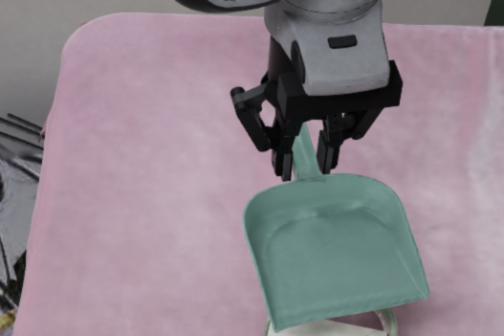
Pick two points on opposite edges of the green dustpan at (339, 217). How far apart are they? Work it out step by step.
Real size: about 13.6 cm
Opposite edges: (247, 246), (400, 199)
Size in pixels = sqrt((400 - 247)^2 + (246 - 199)^2) = 160 px
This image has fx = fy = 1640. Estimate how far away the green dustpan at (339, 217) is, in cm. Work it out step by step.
Distance from the camera = focal length * real size / size in pixels = 1640 * 13.6 / 160 = 139.4 cm
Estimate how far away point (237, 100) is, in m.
1.32
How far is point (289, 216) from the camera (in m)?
1.40
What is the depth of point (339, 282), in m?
1.35
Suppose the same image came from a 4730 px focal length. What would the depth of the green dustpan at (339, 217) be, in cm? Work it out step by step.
Distance from the camera = focal length * real size / size in pixels = 4730 * 13.6 / 160 = 402.1 cm
